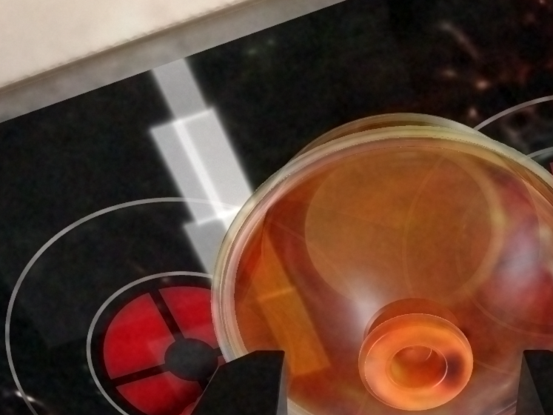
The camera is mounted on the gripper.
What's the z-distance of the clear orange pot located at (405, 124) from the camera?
16.9 centimeters
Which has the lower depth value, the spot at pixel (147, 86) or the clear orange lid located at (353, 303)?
the clear orange lid located at (353, 303)
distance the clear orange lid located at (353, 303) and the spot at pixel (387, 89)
5.8 centimeters
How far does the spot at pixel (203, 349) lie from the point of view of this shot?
23.2 centimeters
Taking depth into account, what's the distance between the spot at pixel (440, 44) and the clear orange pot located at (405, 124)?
2.7 centimeters
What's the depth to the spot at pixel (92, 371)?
23.9 centimeters
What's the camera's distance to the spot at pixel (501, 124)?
19.1 centimeters
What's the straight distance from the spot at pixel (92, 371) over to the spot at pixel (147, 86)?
9.3 centimeters
